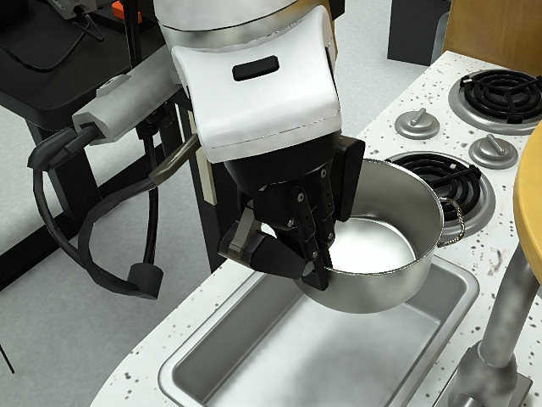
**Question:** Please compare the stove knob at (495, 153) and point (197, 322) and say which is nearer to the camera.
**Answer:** point (197, 322)

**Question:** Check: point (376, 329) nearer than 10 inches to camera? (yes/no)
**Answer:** No.

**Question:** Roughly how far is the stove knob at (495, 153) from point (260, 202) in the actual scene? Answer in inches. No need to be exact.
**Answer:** 15

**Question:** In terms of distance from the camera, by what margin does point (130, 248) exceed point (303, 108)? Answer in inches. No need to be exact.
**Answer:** 45

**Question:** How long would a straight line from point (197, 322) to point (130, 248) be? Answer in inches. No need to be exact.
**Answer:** 36

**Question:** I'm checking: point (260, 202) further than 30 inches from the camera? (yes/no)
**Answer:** No.

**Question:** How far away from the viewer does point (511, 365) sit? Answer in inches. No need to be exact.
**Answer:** 15

